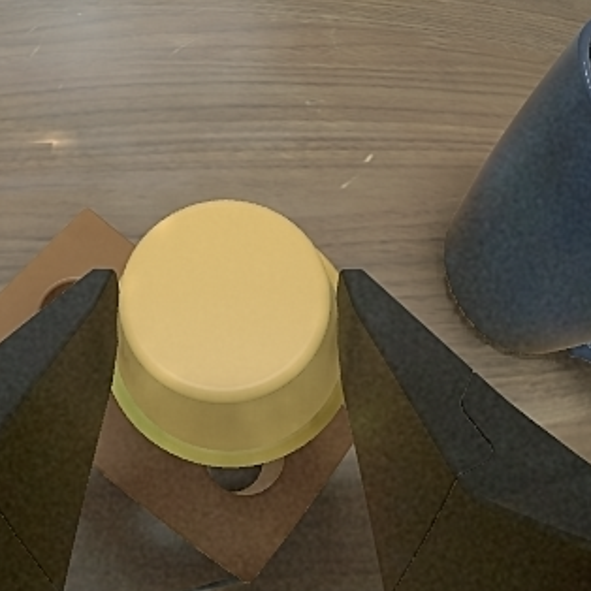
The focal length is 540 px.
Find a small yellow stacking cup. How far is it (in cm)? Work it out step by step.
Location: (207, 292)
Edges: (118, 333), (336, 333)
Size in the image = 336 − 118 = 218 px
Real size ≈ 3.6 cm
Depth = focal length × real size ÷ size in the image = 540 × 3.6 ÷ 218 = 8.9 cm
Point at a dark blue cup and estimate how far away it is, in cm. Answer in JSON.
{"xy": [554, 279], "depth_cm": 13.3}
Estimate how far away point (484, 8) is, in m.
0.28
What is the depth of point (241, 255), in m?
0.09
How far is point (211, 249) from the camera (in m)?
0.09
